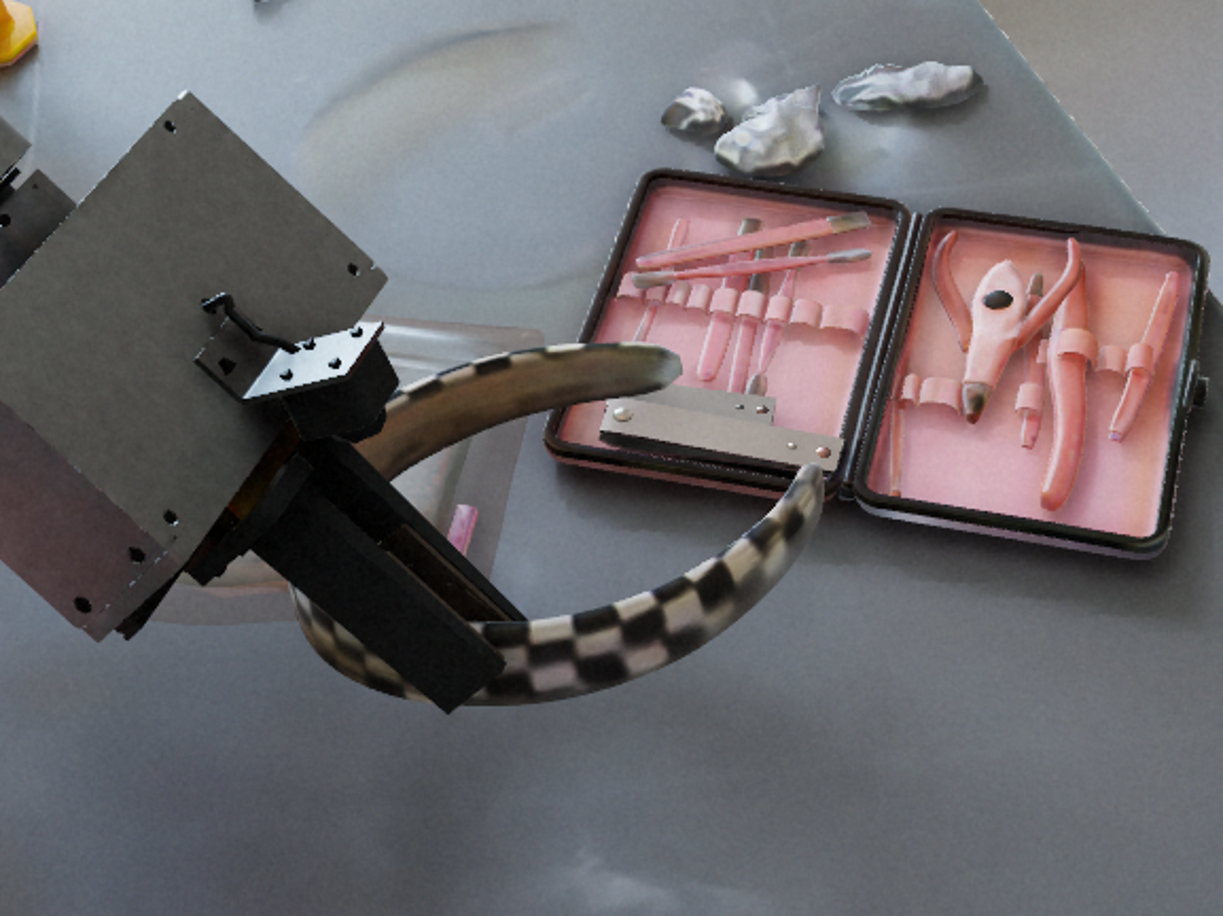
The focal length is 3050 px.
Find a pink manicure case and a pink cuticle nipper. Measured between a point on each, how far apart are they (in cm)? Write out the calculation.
Pink manicure case: pixel (976, 476), depth ≈ 100.4 cm
Pink cuticle nipper: pixel (995, 310), depth ≈ 105.5 cm
Difference in the image plane ≈ 5.3 cm
Depth difference = 105.5 - 100.4 = 5.1 cm
Straight-line distance = sqrt(difference in the image plane^2 + depth difference^2) = sqrt(5.3^2 + 5.1^2) = 7.4 cm
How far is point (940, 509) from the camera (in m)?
0.982
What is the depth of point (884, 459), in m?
1.013
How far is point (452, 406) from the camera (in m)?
0.982
